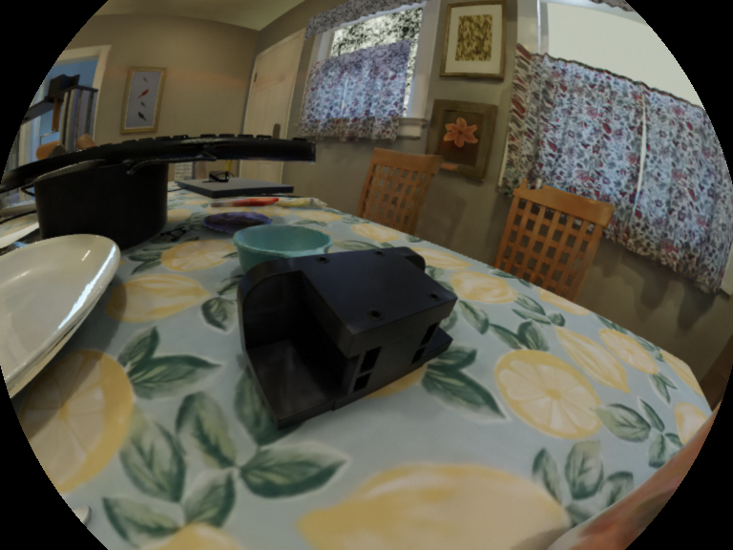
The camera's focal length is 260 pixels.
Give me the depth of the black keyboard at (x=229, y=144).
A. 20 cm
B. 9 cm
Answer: A
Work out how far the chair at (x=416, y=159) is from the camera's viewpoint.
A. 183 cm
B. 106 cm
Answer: B
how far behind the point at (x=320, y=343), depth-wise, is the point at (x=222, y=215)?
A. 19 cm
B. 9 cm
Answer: A
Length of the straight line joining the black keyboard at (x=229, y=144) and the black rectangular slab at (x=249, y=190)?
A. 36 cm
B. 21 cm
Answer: A
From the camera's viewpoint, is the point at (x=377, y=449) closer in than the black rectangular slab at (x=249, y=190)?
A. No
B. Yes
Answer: B
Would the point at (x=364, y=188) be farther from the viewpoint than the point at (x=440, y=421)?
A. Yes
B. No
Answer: A
